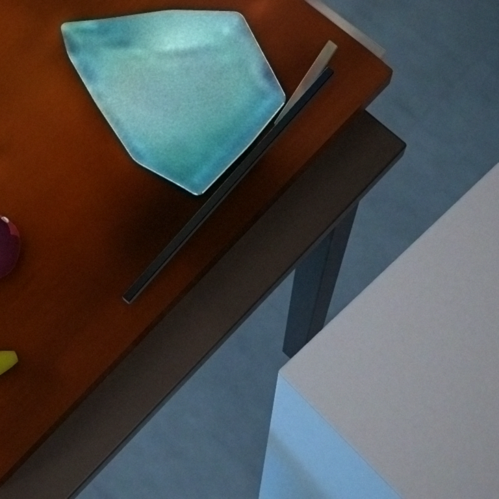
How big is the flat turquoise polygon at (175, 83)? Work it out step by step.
Actual size ≈ 11.5 cm
Edge pixels: (108, 122), (254, 38)
Apparent size = √((254 - 108)² + (122 - 38)²) = 168 px
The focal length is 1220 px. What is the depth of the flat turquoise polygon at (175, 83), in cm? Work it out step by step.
Distance = focal length · actual size / apparent size = 1220 · 11.5 / 168 = 83.5 cm
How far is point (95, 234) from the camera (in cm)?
79.2
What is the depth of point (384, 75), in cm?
81.2
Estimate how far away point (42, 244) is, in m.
0.79
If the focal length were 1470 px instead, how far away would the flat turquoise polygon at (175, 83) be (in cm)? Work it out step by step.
Distance = focal length · actual size / apparent size = 1470 · 11.5 / 168 = 100.6 cm
